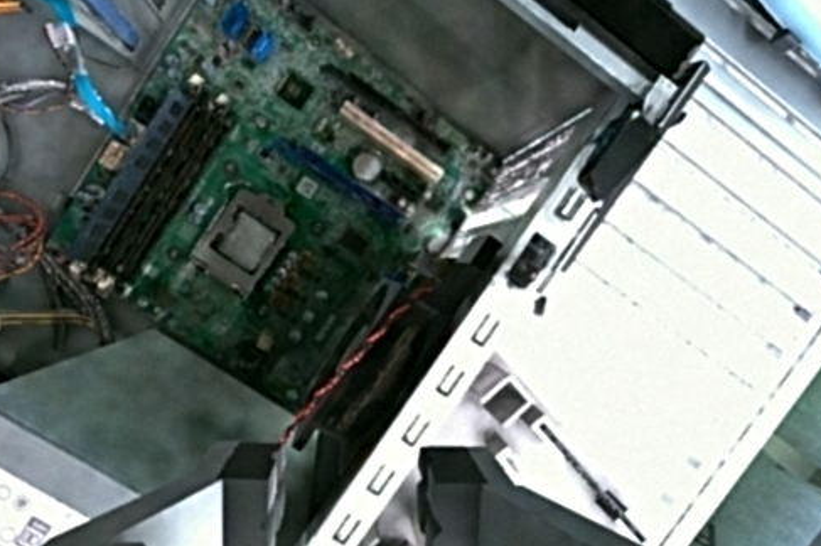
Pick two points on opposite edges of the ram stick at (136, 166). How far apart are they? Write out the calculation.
True size ~ 13.2 cm
Edge pixels: (76, 261), (182, 94)
Size in pixels = sqrt((182 - 76)**2 + (261 - 94)**2) = 198 px
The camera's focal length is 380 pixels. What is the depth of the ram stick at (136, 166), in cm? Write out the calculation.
Distance = focal length * true size / size in pixels = 380 * 13.2 / 198 = 25.3 cm
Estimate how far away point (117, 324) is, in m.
0.292
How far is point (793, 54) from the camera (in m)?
0.320
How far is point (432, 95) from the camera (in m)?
0.265
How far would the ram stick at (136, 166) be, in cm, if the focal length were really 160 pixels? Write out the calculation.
Distance = focal length * true size / size in pixels = 160 * 13.2 / 198 = 10.7 cm
